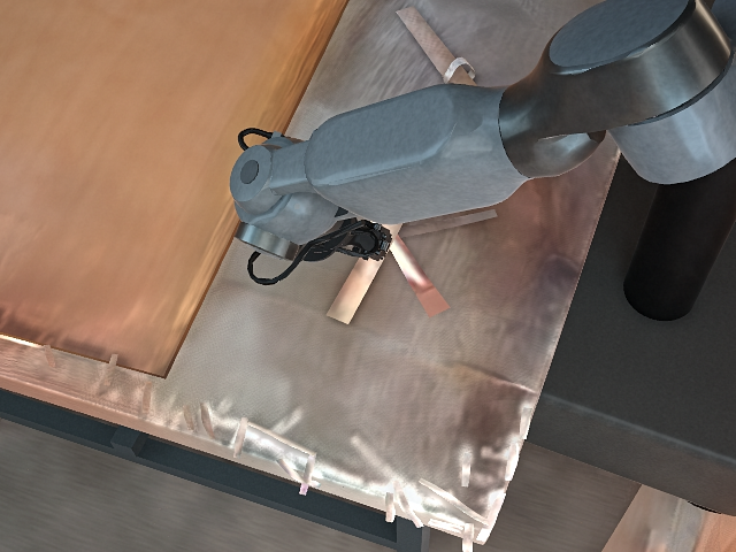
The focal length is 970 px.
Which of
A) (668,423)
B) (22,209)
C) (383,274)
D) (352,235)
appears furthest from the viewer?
(668,423)

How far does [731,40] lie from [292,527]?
4.557 ft

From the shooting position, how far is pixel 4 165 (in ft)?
4.420

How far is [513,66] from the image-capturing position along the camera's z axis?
4.527 feet

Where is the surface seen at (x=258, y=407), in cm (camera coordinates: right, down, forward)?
(-12.6, 15.1, 110.8)

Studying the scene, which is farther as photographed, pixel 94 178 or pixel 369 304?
pixel 94 178

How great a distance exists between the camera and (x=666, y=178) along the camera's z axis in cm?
63.6

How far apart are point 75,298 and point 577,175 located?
667 millimetres

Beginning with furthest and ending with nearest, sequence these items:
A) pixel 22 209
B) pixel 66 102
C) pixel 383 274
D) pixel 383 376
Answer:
pixel 66 102, pixel 22 209, pixel 383 274, pixel 383 376

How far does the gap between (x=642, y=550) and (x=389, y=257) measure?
0.891 meters

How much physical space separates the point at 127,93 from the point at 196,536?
0.853m

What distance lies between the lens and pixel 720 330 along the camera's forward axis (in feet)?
5.568

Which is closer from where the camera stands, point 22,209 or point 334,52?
point 22,209

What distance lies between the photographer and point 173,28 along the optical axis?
1.449 meters

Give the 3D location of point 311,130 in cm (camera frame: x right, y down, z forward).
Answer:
(-7.8, -20.0, 132.7)

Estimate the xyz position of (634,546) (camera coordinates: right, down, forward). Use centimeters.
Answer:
(48.5, 49.3, 175.9)

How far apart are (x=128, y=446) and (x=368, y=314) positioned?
62.4 centimetres

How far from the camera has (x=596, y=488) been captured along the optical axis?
182.5 centimetres

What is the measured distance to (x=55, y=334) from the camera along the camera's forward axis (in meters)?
1.192

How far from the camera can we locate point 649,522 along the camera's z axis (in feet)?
5.846

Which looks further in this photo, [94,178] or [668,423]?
[668,423]

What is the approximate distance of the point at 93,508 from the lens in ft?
6.018

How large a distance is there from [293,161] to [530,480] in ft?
3.940
